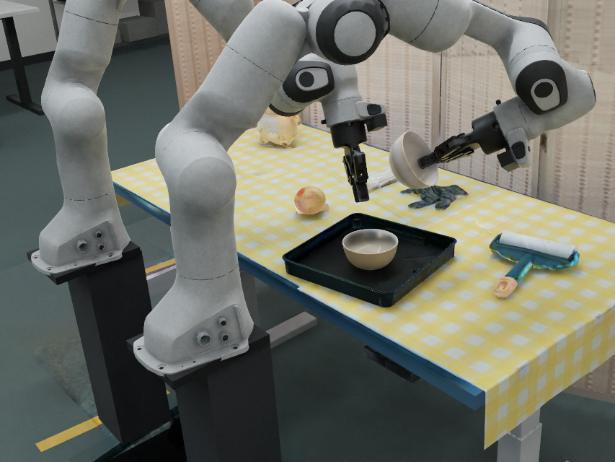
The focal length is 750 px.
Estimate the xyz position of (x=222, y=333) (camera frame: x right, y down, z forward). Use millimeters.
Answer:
(-150, 181, 1326)

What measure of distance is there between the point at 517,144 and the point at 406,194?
21.98 inches

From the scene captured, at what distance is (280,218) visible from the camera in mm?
1867

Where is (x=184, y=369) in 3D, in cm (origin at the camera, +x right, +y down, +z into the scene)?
(-21.0, 23.6, 129.2)

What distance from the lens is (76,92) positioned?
1.529m

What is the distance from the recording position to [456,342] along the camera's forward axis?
1.345 m

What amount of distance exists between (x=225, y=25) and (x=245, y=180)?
24.72 inches

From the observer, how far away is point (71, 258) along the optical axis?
5.470 ft

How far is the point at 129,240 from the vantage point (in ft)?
5.787

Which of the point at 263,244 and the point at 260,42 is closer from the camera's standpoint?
the point at 260,42

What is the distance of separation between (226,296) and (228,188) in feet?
0.776

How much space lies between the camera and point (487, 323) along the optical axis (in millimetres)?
1395

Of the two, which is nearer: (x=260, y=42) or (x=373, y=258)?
(x=260, y=42)

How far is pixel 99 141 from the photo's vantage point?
1.598m

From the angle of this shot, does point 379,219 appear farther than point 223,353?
Yes

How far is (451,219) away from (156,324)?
0.800 meters

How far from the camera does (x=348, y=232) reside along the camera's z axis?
5.779ft
